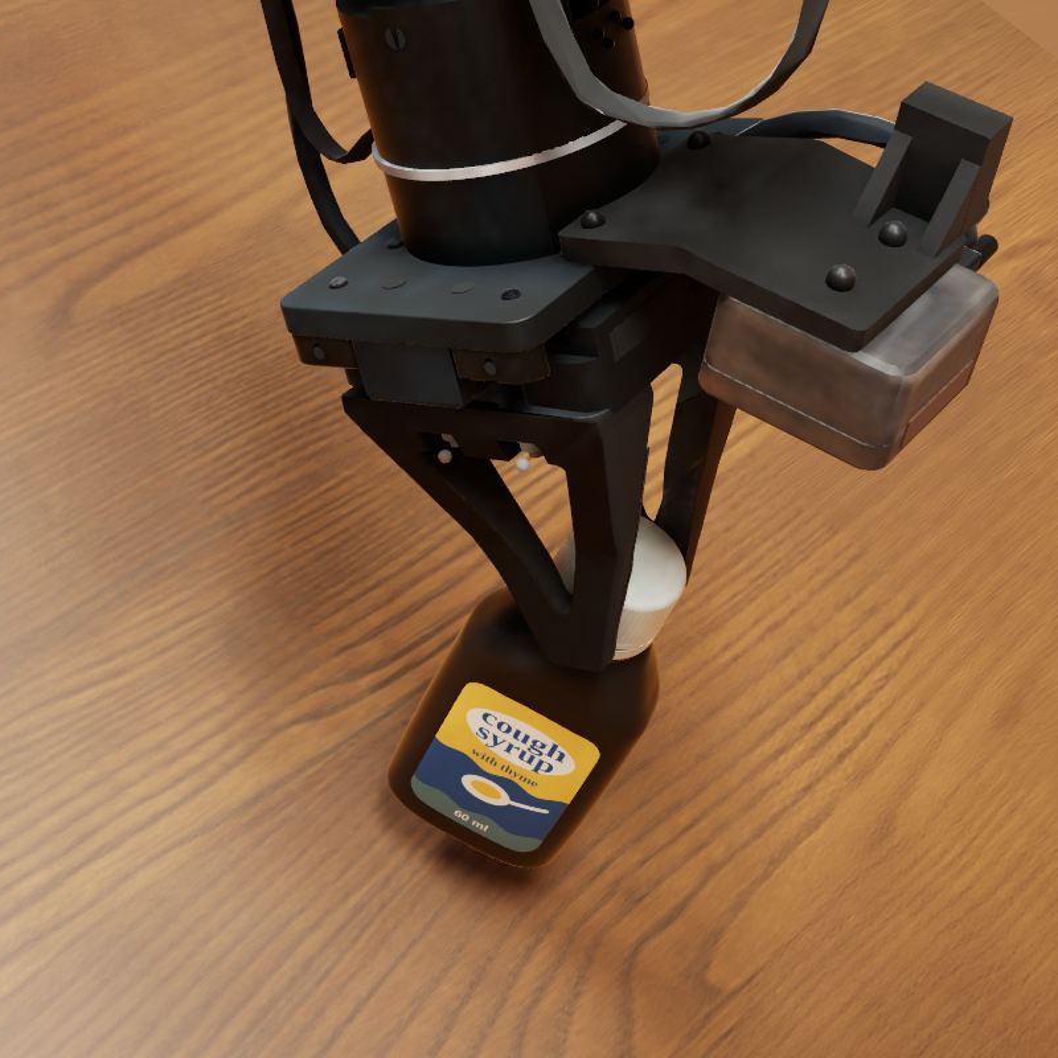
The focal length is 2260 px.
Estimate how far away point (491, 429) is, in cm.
46.8
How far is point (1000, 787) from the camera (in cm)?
68.1
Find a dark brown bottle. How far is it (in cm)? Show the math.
Location: (523, 718)
Edges: (436, 672), (617, 773)
Span in the image = √((617 - 436)² + (773 - 672)²) = 207 px
True span ≈ 5.0 cm
Depth = focal length · true span / span in the image = 2260 · 5.0 / 207 = 54.6 cm
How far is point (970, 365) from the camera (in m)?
0.44
